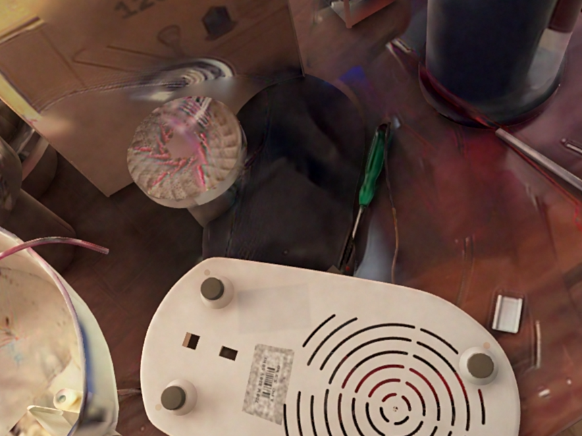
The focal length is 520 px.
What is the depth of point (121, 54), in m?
0.382
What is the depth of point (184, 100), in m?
0.401
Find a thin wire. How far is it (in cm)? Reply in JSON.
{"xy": [388, 185], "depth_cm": 44.7}
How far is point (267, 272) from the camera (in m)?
0.401
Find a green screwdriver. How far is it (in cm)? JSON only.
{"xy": [377, 154], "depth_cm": 45.2}
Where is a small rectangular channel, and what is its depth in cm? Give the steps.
Pixel: (500, 322)
Edge pixels: (504, 331), (509, 297)
Span in pixels = √((509 - 504)² + (331 - 297)²) = 34 px
True span ≈ 2.7 cm
Distance from the camera = focal length · true span / span in pixels = 520 · 2.7 / 34 = 41.3 cm
